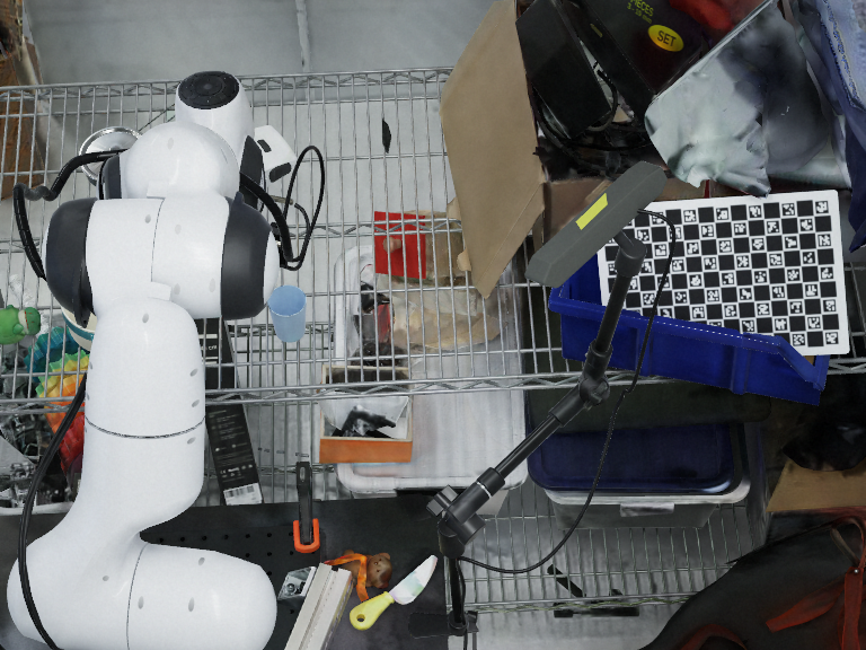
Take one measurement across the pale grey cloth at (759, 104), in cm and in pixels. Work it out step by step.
Real size ≈ 21.0 cm
Endpoints: (677, 178), (806, 63)
Apparent size = √((806 - 677)² + (178 - 63)²) = 173 px
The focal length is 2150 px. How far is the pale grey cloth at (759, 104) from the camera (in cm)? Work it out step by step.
Depth = focal length × real size / apparent size = 2150 × 21.0 / 173 = 261.0 cm
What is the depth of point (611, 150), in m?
2.654
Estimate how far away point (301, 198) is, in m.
3.820
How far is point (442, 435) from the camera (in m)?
3.152
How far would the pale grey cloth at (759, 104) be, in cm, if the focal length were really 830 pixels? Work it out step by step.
Depth = focal length × real size / apparent size = 830 × 21.0 / 173 = 100.8 cm
